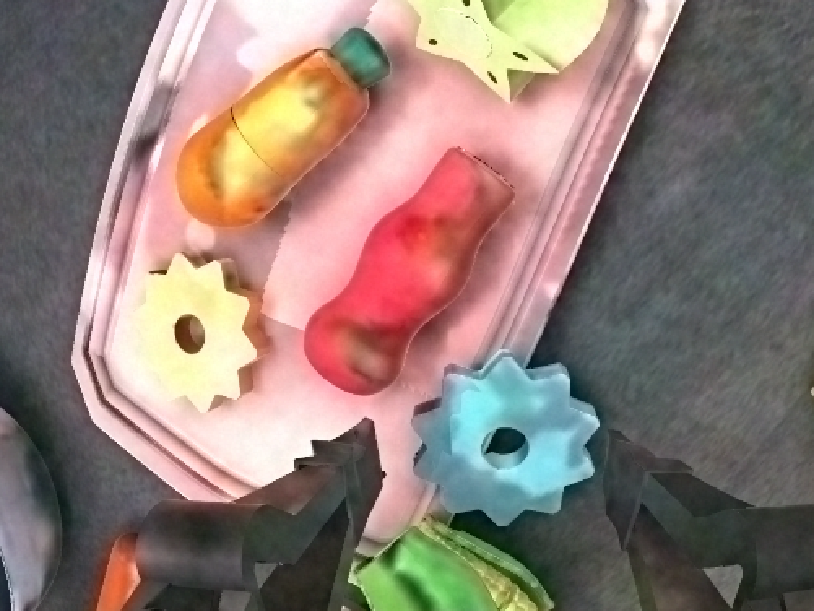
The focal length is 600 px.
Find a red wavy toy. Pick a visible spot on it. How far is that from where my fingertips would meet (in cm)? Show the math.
Where the fingertips would meet: pixel (492, 452), depth ≈ 15.4 cm
Red wavy toy: pixel (358, 355), depth ≈ 15.0 cm
Forward = object depth - fingertip depth = 15.0 - 15.4 = -0.4 cm
Right of the fingertips ≈ -3.4 cm
Down from the fingertips ≈ -2.6 cm
Distance = √(forward² + right² + down²) = √((-0.4)² + (-3.4)² + (-2.6)²) = 4.3 cm
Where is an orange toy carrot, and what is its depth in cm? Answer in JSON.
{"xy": [268, 160], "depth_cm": 14.4}
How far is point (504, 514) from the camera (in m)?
0.170
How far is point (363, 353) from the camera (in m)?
0.150
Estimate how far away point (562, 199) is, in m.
0.150
